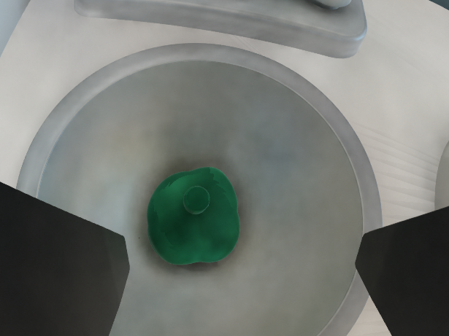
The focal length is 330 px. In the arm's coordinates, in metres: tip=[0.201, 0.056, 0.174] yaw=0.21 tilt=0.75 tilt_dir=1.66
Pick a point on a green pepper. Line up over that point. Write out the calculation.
Green pepper: pixel (185, 202)
Going straight down, the gripper lands at: (208, 264)
Offset right in the picture ≈ -0.015 m
Offset up in the picture ≈ 0.026 m
Picture right, in the arm's axes = (cos(yaw), sin(yaw)) = (cos(0.21), sin(0.21)) = (0.978, 0.208)
Picture up, in the arm's axes = (-sin(yaw), cos(yaw)) = (-0.208, 0.978)
Move = offset right × picture right + offset up × picture up = -0.015 × (0.978, 0.208) + 0.026 × (-0.208, 0.978) = (-0.020, 0.022) m
Goal = tip + move = (0.201, 0.056) + (-0.020, 0.022) = (0.181, 0.078) m
Length of the move = √((-0.020)² + 0.022²) = 0.030 m
Lined up before moving (within 0.02 m)? 0.030 ≥ 0.02, so no
